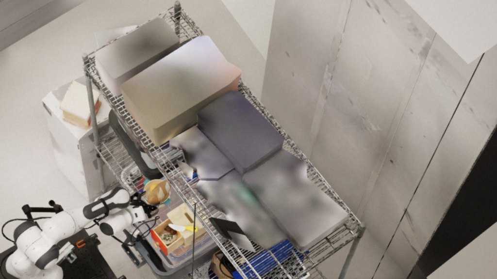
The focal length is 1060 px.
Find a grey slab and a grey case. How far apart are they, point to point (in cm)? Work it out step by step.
Grey slab: at (201, 150), depth ≈ 446.4 cm
Grey case: at (282, 178), depth ≈ 439.2 cm
Gap in the image plane ≈ 35.8 cm
Depth gap = 446.4 - 439.2 = 7.2 cm
Distance = √(gap in the image plane² + depth gap²) = √(35.8² + 7.2²) = 36.5 cm
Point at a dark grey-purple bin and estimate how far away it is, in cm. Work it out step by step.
Pixel: (223, 116)
Edge pixels: (218, 149), (260, 112)
Apparent size = √((260 - 218)² + (149 - 112)²) = 56 px
Physical size ≈ 23.3 cm
Distance from the camera = focal length × physical size / apparent size = 1060 × 23.3 / 56 = 441.0 cm
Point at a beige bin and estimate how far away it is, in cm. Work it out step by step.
Pixel: (191, 81)
Edge pixels: (134, 119), (226, 60)
Apparent size = √((226 - 134)² + (119 - 60)²) = 109 px
Physical size ≈ 46.2 cm
Distance from the camera = focal length × physical size / apparent size = 1060 × 46.2 / 109 = 449.3 cm
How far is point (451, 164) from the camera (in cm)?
478.2
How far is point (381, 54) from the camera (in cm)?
475.4
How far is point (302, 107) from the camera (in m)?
5.83
